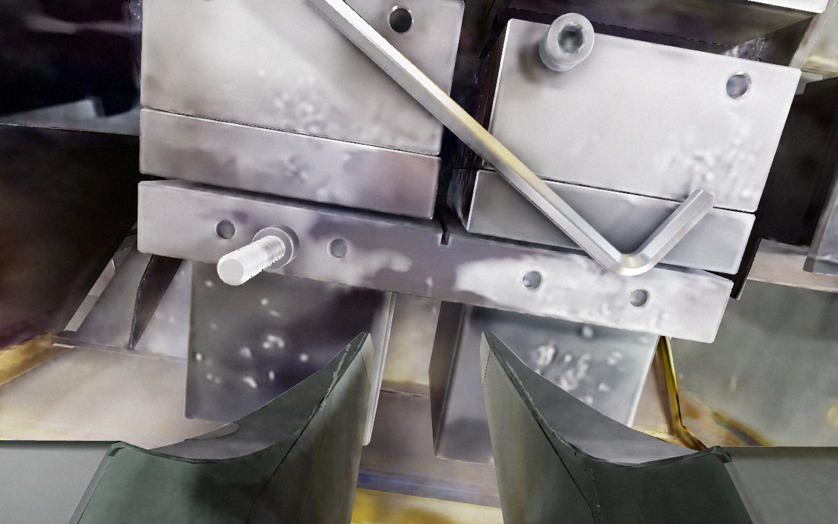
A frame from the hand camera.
- How far across, left or right, is the socket bolt at (572, 33) from the jaws, in cm? Positive means right.
= +4.8
- Measure how far pixel (455, 116) is from the gripper's fingertips. (in cm)
= 7.5
- Give me the side offset to pixel (601, 401), measured from the fingertips. (in cm) Count right as positive.
= +8.5
- What lateral correction lines the TCP up with pixel (240, 177), in cm? Use signs: + is right.
= -7.2
- What's the forward offset of the socket bolt at (572, 33) from the fingertips along the tool axis, in cm?
= 7.5
